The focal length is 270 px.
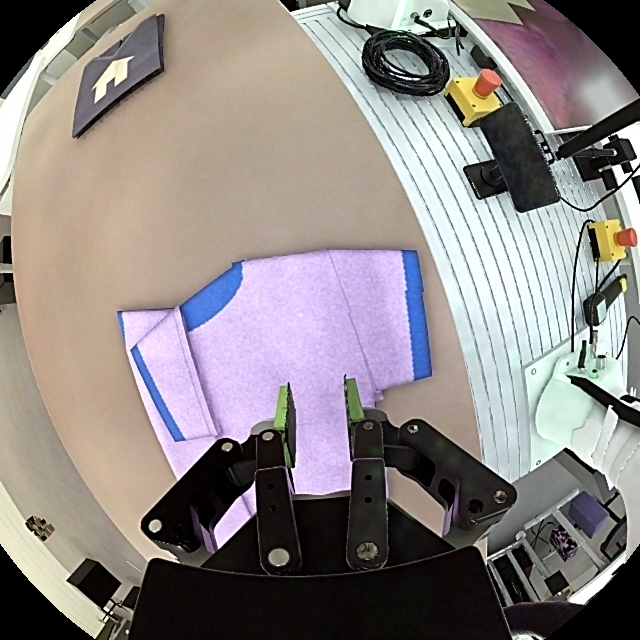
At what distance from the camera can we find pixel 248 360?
8.85 inches

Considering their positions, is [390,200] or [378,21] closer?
[390,200]

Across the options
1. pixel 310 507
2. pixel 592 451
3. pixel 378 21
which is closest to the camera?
pixel 310 507

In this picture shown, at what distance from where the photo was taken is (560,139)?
0.962 ft

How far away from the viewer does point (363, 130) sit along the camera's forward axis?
0.200 metres

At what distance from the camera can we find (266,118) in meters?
0.204

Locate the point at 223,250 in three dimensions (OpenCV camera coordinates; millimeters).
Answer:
(-85, -61, 221)

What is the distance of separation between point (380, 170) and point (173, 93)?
0.265m

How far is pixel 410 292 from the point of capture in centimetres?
20.9

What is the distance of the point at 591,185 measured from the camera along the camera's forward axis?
297 millimetres

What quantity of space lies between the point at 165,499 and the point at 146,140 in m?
0.336

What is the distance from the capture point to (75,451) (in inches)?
10.79

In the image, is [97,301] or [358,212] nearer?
[358,212]

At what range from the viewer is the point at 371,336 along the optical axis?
8.47 inches

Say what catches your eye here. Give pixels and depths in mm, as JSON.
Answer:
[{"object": "phone stand", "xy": [487, 172], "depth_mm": 310}, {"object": "emergency stop button", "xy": [483, 100], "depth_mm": 259}, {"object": "enabling switch", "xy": [618, 287], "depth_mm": 286}, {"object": "folded shirt", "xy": [147, 68], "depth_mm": 184}]

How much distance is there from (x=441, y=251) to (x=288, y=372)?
27.1cm

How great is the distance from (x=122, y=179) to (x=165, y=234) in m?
0.108

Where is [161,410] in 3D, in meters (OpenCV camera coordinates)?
(-0.160, 0.092, 0.229)
